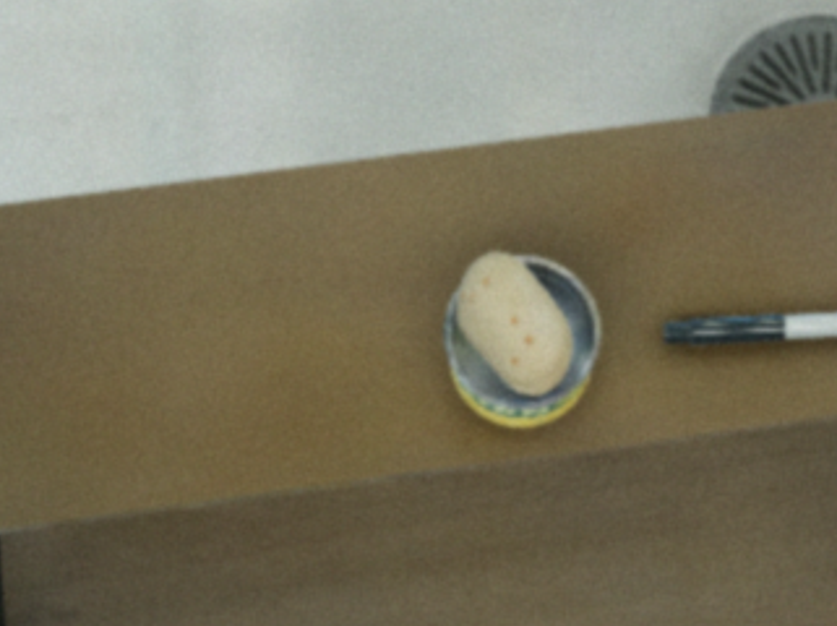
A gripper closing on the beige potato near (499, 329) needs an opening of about 3.6 centimetres.
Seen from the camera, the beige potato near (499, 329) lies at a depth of 68.9 centimetres.
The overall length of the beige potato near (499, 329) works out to 5.8 centimetres.
